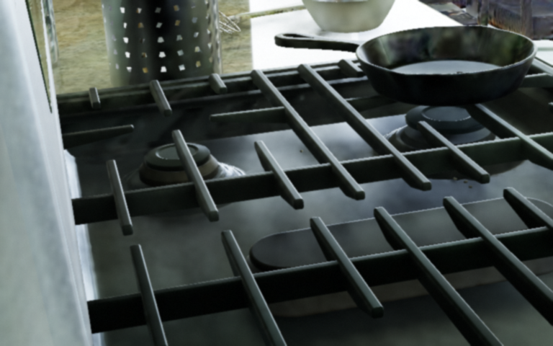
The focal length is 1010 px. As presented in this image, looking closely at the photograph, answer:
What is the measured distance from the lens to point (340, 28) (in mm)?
1213

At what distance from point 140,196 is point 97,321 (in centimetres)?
16.0

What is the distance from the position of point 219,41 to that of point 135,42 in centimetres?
9.6

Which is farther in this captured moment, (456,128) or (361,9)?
(361,9)

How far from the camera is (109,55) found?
40.85 inches

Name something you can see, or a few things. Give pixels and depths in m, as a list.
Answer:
- gas stove [293,279]: 0.585 m
- black frying pan [468,75]: 0.820 m
- black stovetop [392,158]: 0.747 m

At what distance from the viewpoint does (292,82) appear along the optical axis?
1003 mm

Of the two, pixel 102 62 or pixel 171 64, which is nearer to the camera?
pixel 171 64

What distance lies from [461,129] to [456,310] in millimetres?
365

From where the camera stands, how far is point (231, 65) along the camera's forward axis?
111.8 cm

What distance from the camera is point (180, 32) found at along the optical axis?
39.23 inches

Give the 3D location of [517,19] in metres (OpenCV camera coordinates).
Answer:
(0.752, -0.480, 3.153)

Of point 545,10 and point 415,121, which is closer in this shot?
point 415,121

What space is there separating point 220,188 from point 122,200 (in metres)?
0.074

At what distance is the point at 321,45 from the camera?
952 mm

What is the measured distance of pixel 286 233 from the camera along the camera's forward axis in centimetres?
69.8

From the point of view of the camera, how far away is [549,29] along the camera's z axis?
3136mm

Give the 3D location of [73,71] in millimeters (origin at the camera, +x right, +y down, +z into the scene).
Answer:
(-228, -114, 1134)
